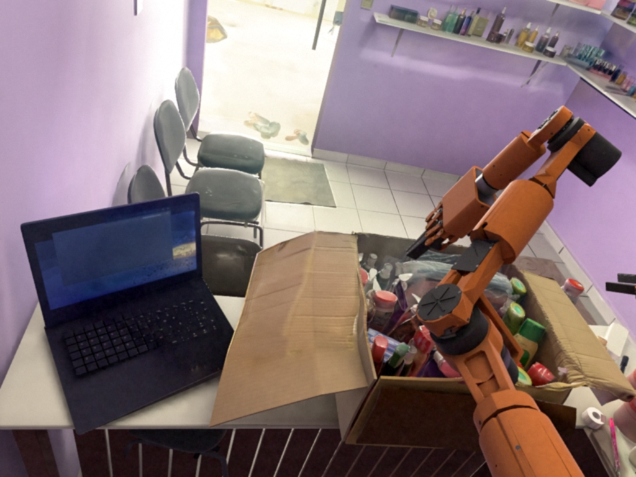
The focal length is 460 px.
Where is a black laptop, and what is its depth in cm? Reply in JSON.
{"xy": [127, 310], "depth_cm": 99.2}
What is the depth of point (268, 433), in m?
1.50
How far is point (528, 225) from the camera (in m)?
0.54
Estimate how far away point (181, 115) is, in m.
2.38
